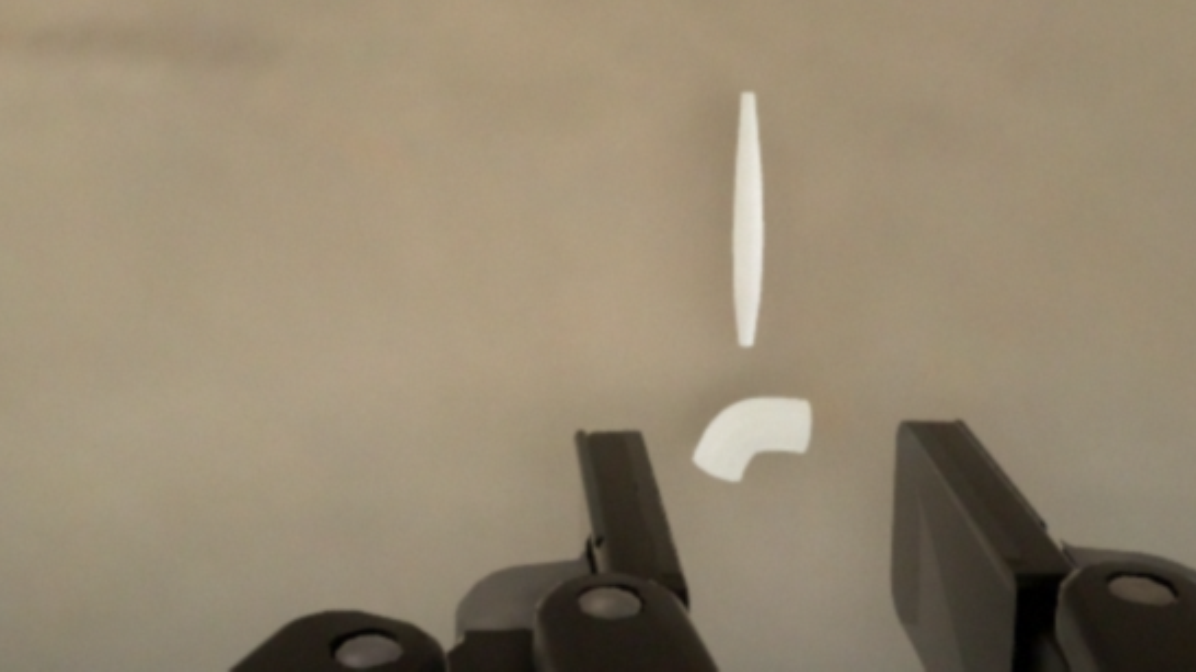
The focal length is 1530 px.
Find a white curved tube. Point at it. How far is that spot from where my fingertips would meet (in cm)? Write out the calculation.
Where the fingertips would meet: at (765, 513), depth ≈ 16.3 cm
White curved tube: at (750, 419), depth ≈ 17.2 cm
Forward = object depth - fingertip depth = 17.2 - 16.3 = 0.9 cm
Right of the fingertips ≈ 0.0 cm
Down from the fingertips ≈ -0.8 cm
Straight-line distance = √(forward² + right² + down²) = √(0.9² + 0.0² + (-0.8)²) = 1.2 cm
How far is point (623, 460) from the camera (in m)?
0.151
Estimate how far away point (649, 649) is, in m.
0.109
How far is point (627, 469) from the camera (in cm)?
14.9
